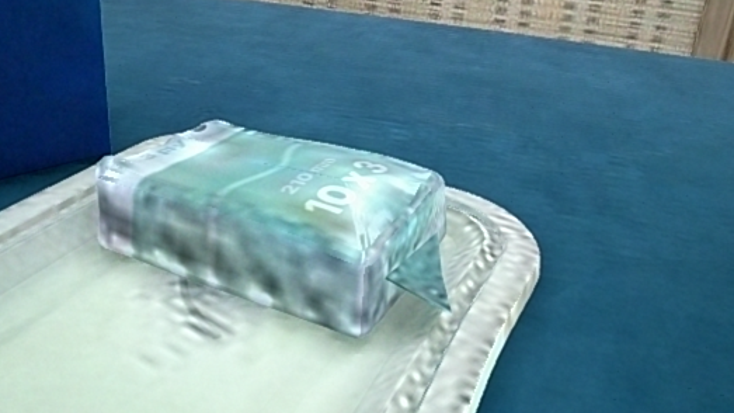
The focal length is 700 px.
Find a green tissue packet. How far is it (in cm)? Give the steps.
Position in the image: (192, 208)
Opposite edges: (96, 190), (440, 261)
Apparent size = sqrt((440 - 96)^2 + (261 - 190)^2) = 351 px
Actual size ≈ 8.1 cm
Distance from the camera = focal length * actual size / apparent size = 700 * 8.1 / 351 = 16.2 cm
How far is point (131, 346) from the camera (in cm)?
14.1
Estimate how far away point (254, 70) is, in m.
0.313
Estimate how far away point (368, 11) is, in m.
0.696
